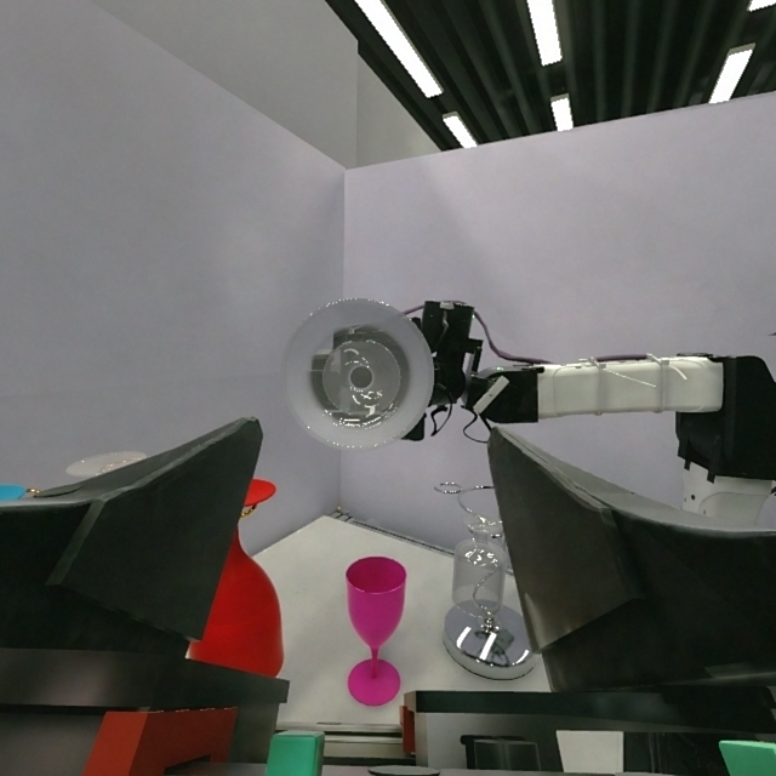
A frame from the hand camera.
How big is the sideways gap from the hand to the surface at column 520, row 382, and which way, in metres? right by 0.142
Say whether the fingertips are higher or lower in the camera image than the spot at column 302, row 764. higher
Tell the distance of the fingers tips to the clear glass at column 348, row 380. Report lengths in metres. 0.106
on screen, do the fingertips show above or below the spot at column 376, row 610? above
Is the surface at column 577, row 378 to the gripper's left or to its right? right
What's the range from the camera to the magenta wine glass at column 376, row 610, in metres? 0.490
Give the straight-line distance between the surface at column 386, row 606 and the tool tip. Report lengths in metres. 0.440
